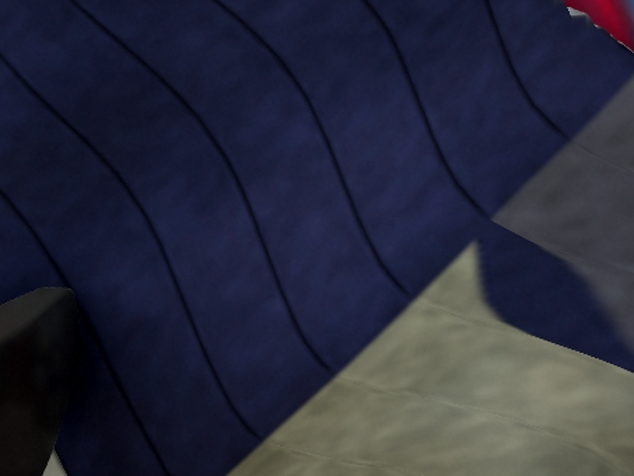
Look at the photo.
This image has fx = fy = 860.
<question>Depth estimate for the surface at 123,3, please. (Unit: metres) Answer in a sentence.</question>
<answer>Looking through the camera, the surface at 123,3 is about 0.106 metres away.</answer>
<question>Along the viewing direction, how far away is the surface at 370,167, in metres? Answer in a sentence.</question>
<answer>The surface at 370,167 lies at roughly 0.109 metres from the camera.</answer>
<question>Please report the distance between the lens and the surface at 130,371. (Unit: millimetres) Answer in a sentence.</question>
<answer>The z-distance from the camera to the surface at 130,371 is 114 millimetres.</answer>
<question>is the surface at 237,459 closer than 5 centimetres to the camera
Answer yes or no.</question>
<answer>No.</answer>
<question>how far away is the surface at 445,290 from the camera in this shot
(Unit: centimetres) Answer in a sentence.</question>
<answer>The estimated depth of the surface at 445,290 from the camera is 10.8 centimetres.</answer>
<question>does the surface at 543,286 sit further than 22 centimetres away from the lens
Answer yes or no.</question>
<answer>No.</answer>
